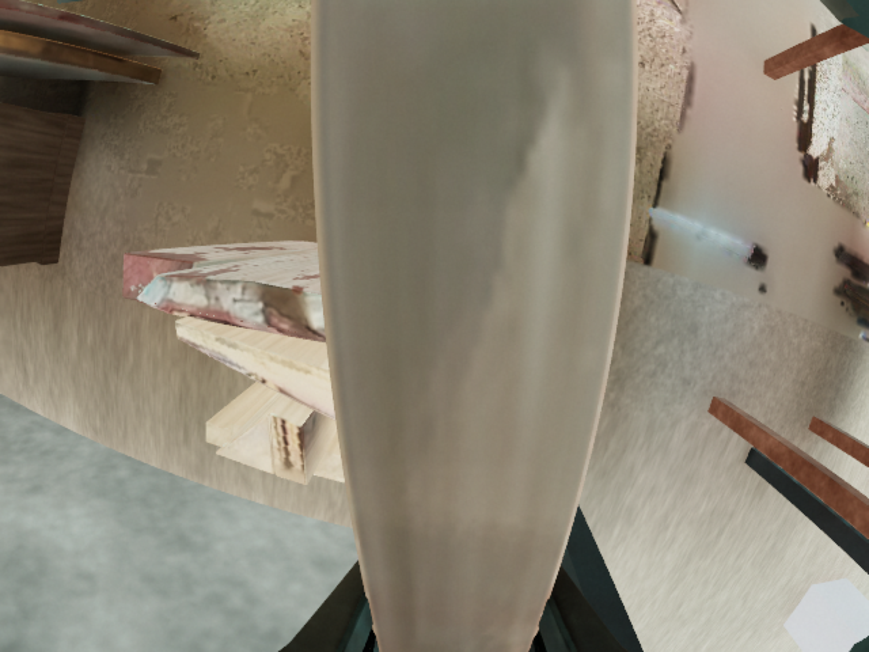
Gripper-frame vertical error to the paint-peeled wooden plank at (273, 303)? 0.8 centimeters up
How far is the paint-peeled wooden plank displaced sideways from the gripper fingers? 10.9 centimeters to the left
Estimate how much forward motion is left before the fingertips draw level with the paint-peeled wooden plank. Approximately 17.4 centimeters
